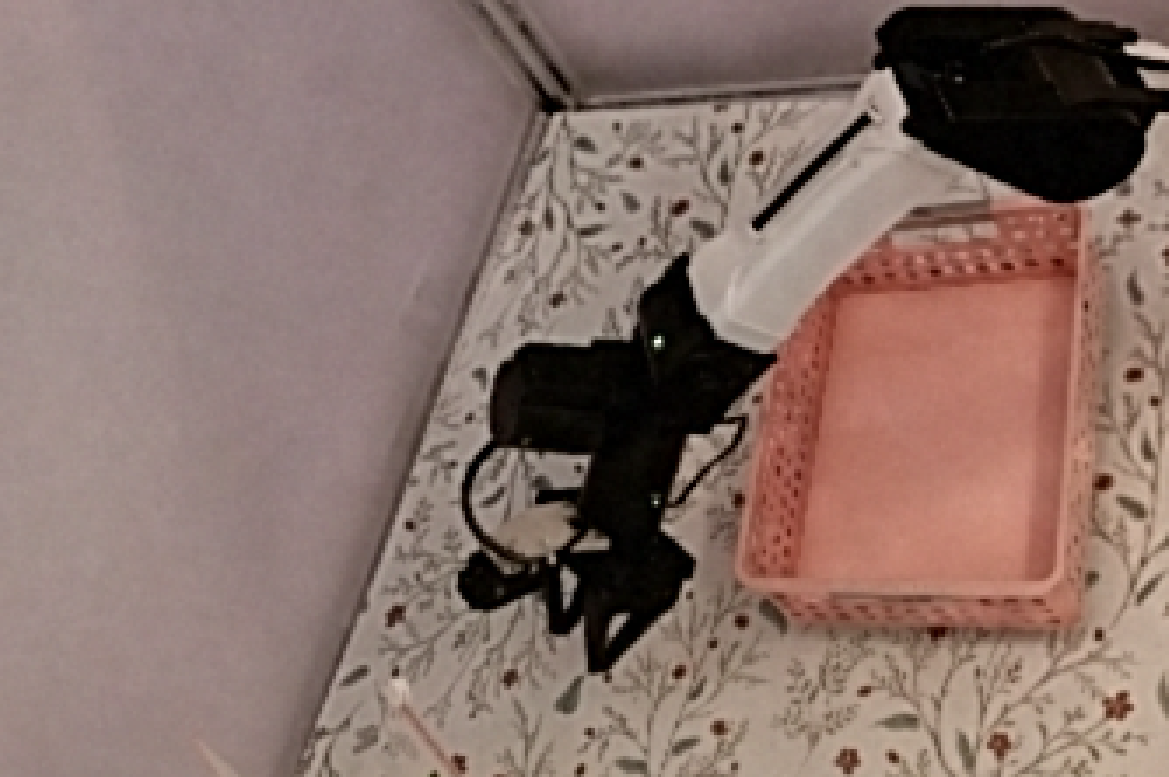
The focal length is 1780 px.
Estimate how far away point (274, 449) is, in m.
1.39
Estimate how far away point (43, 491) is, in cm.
119.7
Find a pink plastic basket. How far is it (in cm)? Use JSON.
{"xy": [918, 502], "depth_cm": 122.0}
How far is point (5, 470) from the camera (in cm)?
117.1
